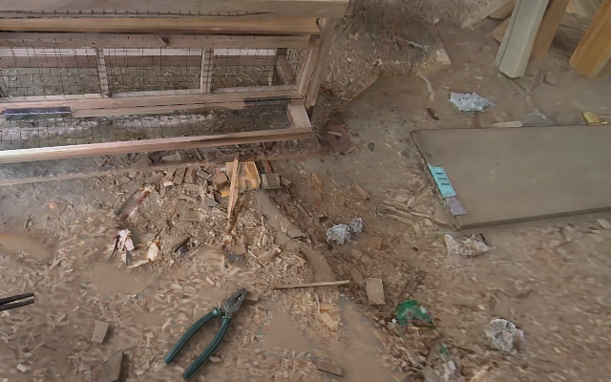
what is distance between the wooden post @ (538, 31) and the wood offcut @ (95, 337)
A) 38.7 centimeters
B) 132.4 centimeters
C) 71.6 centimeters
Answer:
B
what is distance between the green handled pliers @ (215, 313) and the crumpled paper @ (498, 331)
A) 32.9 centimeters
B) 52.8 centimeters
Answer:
B
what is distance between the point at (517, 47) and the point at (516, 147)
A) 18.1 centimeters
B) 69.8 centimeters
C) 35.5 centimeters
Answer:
C
